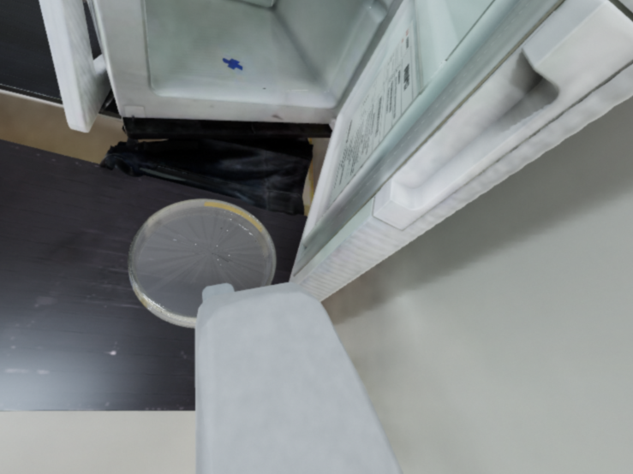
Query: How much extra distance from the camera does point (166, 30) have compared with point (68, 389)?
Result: I'd say 14.2 centimetres.
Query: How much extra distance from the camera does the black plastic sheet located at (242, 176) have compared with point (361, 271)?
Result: I'd say 18.6 centimetres.
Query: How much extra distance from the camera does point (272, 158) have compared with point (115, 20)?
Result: I'd say 20.7 centimetres.
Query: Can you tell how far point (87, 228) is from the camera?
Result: About 28.6 centimetres.
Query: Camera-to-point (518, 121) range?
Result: 10.6 centimetres.
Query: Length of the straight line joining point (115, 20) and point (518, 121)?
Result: Estimated: 31.9 centimetres.
